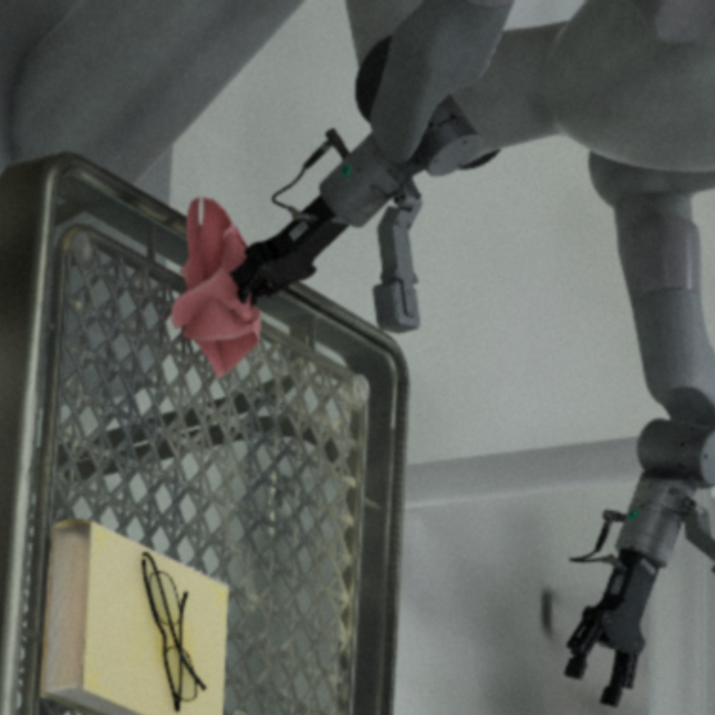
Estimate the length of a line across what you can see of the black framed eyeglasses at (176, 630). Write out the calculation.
Real span ≈ 12.0 cm
Edges: (162, 571), (193, 699)
Span in pixels = √((193 - 162)² + (699 - 571)²) = 132 px
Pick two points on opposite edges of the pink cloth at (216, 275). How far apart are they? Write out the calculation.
Real span ≈ 16.8 cm
Edges: (216, 202), (216, 377)
Span in pixels = 377 - 202 = 175 px
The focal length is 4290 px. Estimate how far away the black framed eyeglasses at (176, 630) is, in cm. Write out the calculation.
Depth = focal length × real span / span in pixels = 4290 × 12.0 / 132 = 390.0 cm
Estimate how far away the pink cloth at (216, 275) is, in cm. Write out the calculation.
Depth = focal length × real span / span in pixels = 4290 × 16.8 / 175 = 411.8 cm
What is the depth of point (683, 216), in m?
4.487
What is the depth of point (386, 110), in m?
3.902
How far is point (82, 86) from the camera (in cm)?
448.8
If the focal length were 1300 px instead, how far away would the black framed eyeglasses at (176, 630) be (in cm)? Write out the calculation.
Depth = focal length × real span / span in pixels = 1300 × 12.0 / 132 = 118.2 cm
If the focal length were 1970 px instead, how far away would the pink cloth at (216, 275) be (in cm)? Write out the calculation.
Depth = focal length × real span / span in pixels = 1970 × 16.8 / 175 = 189.1 cm
